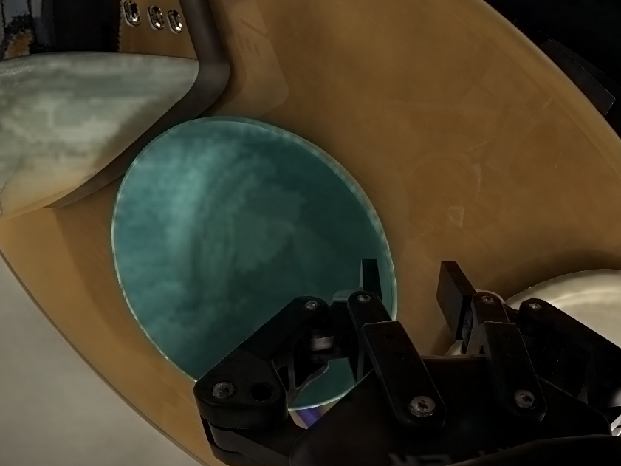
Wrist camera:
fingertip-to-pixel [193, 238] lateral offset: Left 14 centimetres
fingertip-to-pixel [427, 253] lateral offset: Right 2 centimetres
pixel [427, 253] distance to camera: 22 centimetres
